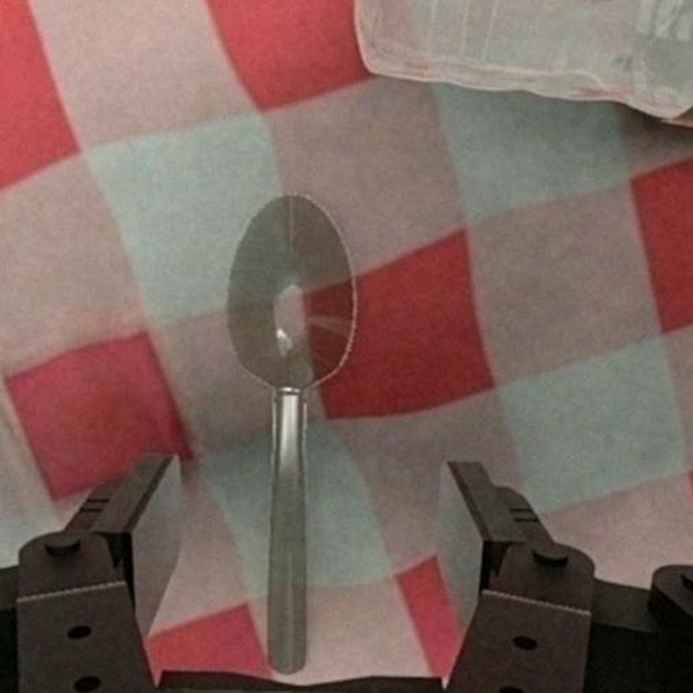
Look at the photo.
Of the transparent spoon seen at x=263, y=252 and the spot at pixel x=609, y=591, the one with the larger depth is the transparent spoon seen at x=263, y=252.
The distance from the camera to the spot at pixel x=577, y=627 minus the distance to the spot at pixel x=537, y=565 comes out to -2.4 centimeters.
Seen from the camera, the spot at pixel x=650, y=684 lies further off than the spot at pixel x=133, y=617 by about 2.1 centimeters.
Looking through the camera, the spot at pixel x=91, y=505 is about 13.2 centimeters away.
